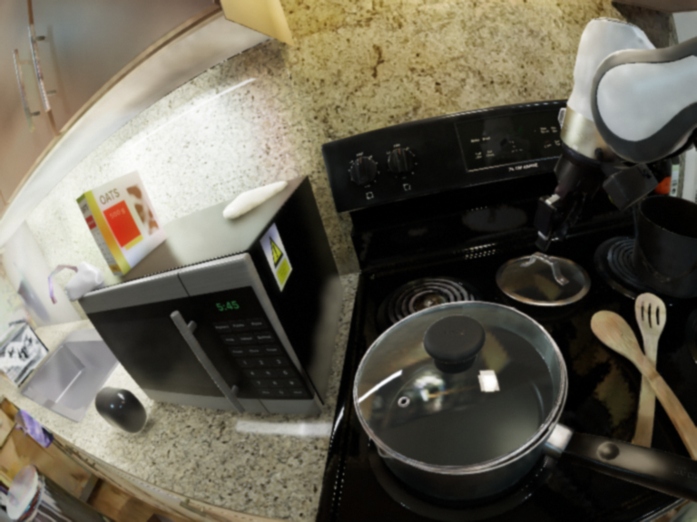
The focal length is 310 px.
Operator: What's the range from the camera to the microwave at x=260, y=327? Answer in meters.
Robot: 0.361 m or so.
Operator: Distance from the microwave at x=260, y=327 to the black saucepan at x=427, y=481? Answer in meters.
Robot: It comes to 0.254 m.
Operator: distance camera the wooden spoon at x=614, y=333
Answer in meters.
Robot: Estimated at 0.311 m.
